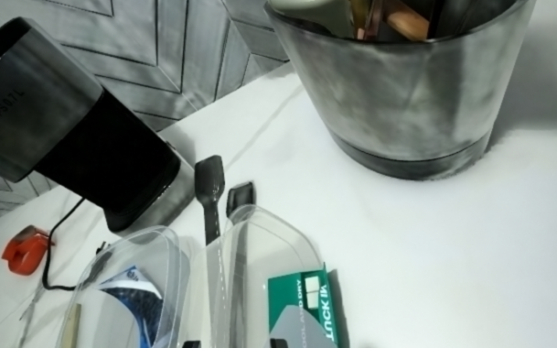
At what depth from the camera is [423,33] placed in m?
0.24

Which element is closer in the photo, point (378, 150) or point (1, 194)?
point (378, 150)

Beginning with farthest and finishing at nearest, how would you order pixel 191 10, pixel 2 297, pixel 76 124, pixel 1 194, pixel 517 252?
1. pixel 1 194
2. pixel 2 297
3. pixel 191 10
4. pixel 76 124
5. pixel 517 252

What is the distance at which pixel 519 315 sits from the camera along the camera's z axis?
0.18 meters

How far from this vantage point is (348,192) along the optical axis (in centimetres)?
28.3

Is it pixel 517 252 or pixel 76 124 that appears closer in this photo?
pixel 517 252

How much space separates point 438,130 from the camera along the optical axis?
19.9cm

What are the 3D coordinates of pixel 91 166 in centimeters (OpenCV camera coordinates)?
(-28.5, -1.1, 39.2)

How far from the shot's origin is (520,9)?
146mm

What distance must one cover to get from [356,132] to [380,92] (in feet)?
0.19

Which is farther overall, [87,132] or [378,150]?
[87,132]

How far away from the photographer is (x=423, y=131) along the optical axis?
0.659ft

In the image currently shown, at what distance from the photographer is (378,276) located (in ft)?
0.74

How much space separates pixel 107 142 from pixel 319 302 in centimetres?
37.6

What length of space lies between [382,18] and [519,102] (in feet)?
0.45

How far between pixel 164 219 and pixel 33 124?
18.3 centimetres

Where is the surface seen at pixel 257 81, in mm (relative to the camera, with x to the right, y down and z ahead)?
(-40, -161, 495)

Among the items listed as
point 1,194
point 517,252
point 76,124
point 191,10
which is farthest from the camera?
point 1,194

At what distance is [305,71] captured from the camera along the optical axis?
0.740 ft

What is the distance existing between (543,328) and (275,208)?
0.708 ft

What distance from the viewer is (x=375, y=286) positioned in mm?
222

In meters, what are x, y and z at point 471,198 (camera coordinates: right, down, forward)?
(0.149, 0.020, 0.233)

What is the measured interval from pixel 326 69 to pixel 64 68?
0.808ft
